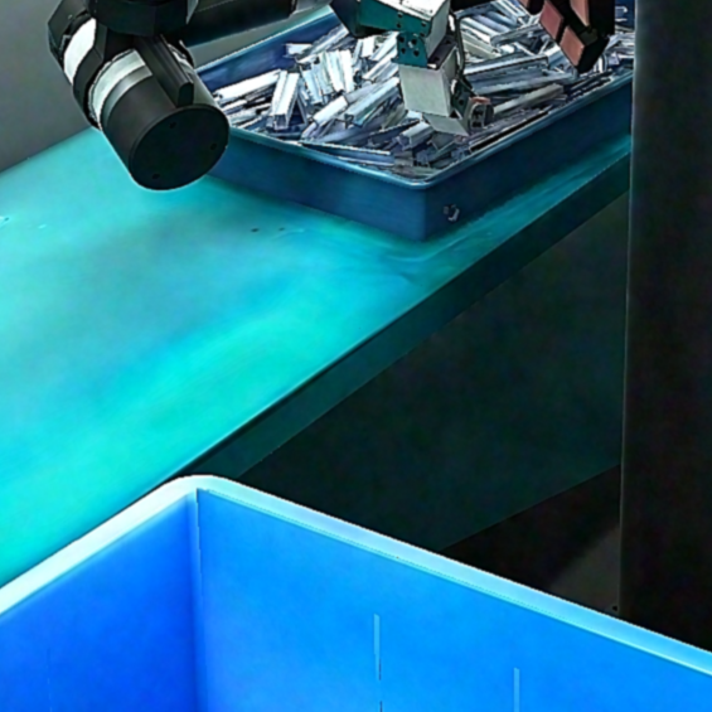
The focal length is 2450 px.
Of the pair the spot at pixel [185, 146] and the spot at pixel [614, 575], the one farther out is the spot at pixel [614, 575].
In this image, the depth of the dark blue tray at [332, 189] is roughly one hundred sixty-eight centimetres.
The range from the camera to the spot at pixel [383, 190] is one hundred sixty-four centimetres.
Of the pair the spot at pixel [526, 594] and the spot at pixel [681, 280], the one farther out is the spot at pixel [681, 280].
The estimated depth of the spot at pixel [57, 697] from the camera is one hundred thirty centimetres.
